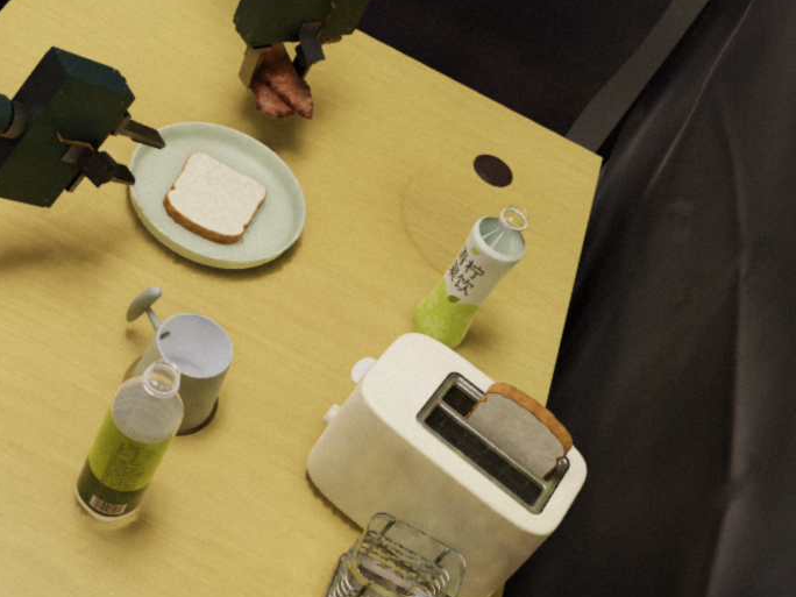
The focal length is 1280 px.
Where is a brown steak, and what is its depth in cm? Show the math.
Location: (263, 99)
Edge pixels: (250, 87), (283, 118)
Size in the image = √((283 - 250)² + (118 - 87)²) = 45 px
True size ≈ 5.7 cm
Distance from the camera = focal length · true size / size in the image = 1280 · 5.7 / 45 = 162.1 cm
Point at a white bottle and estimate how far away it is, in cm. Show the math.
Location: (438, 313)
Edge pixels: (455, 258), (495, 286)
Size in the image = √((495 - 455)² + (286 - 258)²) = 49 px
True size ≈ 5.5 cm
Distance from the camera = focal length · true size / size in the image = 1280 · 5.5 / 49 = 143.7 cm
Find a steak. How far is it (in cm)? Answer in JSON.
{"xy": [292, 96], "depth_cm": 152.7}
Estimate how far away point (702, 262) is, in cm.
159.2
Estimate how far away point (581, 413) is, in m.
1.724
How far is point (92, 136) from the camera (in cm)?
122.3
